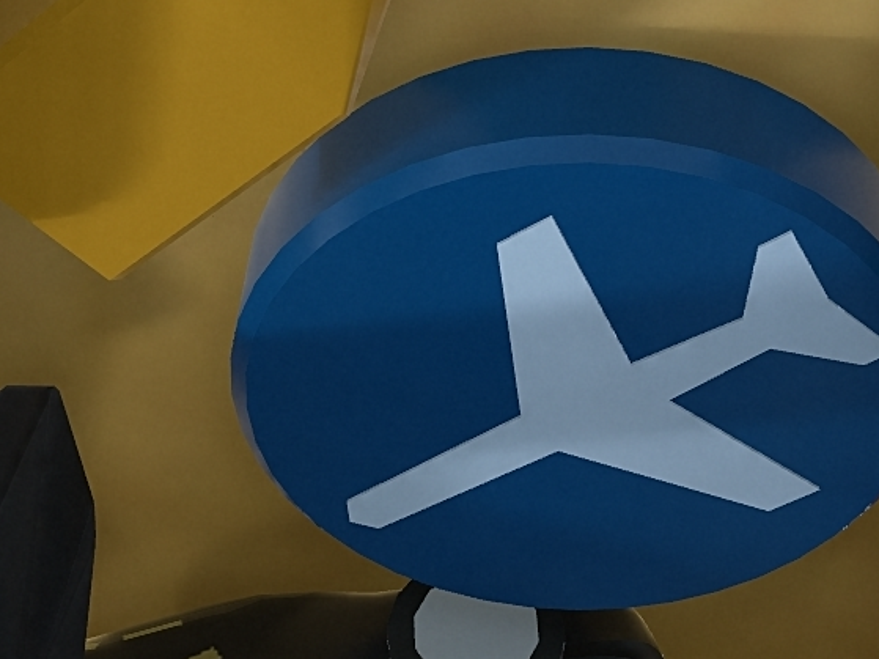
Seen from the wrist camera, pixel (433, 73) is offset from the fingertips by 5 mm to the left.
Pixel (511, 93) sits 21 mm from the gripper's fingertips.
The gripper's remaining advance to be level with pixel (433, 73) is 10 mm.
